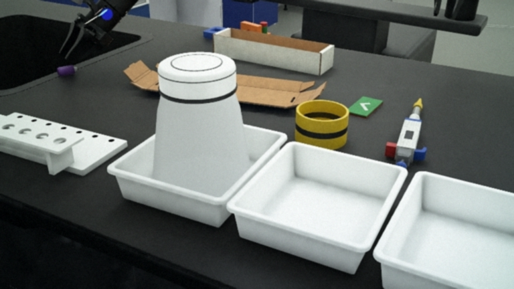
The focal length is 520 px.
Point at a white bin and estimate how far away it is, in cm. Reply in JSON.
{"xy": [320, 186], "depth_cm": 70.1}
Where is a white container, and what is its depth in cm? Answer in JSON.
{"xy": [193, 87], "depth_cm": 59.8}
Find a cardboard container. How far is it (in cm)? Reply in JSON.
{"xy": [251, 49], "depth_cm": 114.3}
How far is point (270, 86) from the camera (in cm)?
101.6
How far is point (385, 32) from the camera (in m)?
1.47
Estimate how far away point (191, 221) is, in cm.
63.7
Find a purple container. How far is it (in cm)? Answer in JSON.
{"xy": [60, 73], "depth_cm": 106.7}
